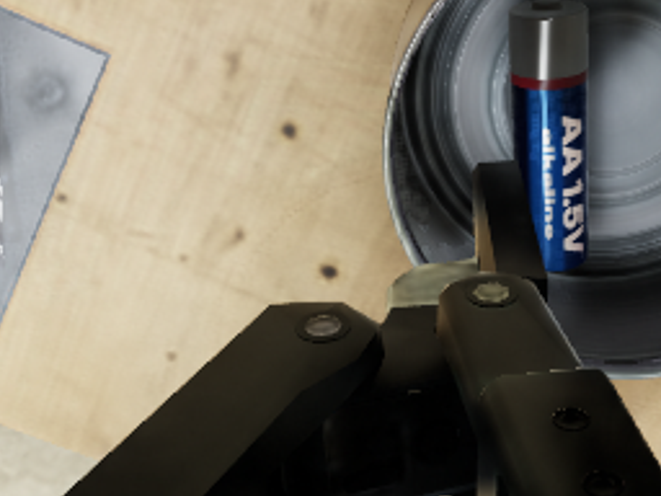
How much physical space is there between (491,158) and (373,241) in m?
0.030

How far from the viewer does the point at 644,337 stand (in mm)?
214

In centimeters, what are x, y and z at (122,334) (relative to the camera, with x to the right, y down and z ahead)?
(-4.3, 1.8, 24.7)

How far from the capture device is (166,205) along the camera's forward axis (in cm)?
23.4

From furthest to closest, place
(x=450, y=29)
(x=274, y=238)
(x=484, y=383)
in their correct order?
1. (x=274, y=238)
2. (x=450, y=29)
3. (x=484, y=383)

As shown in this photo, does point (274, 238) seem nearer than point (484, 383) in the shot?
No

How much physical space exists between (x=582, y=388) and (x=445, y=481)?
32 mm

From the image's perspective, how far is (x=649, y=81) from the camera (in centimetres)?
21.3

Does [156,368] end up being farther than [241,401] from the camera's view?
Yes

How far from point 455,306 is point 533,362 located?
14mm

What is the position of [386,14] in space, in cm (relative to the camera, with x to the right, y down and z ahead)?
(1.0, -4.3, 21.4)

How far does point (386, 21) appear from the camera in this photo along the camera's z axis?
8.45 inches

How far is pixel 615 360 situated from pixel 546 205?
3.1cm

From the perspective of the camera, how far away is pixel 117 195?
23.4cm

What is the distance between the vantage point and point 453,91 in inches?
8.58

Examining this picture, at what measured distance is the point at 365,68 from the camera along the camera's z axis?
219 millimetres

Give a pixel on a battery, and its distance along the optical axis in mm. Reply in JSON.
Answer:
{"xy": [535, 130], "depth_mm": 206}

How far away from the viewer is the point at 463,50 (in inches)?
8.44
